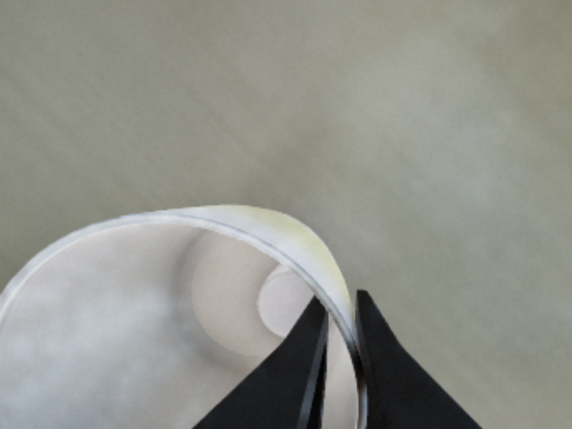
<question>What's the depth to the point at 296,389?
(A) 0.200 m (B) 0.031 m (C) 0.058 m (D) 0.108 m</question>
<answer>C</answer>
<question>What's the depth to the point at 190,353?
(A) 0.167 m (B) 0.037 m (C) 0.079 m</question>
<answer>A</answer>
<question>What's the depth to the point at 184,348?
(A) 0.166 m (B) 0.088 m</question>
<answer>A</answer>
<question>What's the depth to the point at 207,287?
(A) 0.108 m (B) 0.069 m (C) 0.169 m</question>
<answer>C</answer>
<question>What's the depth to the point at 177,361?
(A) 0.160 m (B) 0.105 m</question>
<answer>A</answer>
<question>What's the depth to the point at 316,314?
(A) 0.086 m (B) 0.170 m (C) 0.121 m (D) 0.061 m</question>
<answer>A</answer>
